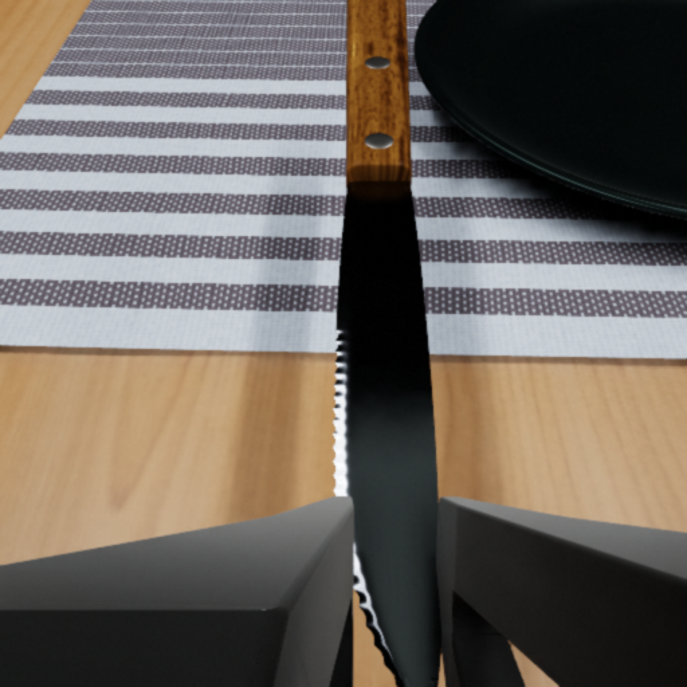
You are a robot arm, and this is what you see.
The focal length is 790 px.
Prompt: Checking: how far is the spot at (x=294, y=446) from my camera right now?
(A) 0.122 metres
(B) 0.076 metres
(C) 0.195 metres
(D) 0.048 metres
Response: C

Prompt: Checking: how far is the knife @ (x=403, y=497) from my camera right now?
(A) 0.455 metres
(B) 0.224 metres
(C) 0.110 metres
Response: C

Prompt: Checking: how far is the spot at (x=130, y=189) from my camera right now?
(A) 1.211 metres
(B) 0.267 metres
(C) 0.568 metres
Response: B

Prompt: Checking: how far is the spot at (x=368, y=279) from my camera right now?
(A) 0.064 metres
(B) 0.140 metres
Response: B

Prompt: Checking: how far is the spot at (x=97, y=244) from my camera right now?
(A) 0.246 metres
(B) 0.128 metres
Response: A

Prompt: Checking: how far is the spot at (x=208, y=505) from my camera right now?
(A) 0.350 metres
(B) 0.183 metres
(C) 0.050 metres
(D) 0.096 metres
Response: B

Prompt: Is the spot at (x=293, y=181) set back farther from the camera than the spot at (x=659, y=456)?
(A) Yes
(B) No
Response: A

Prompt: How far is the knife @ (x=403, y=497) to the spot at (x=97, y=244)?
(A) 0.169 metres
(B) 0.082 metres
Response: A

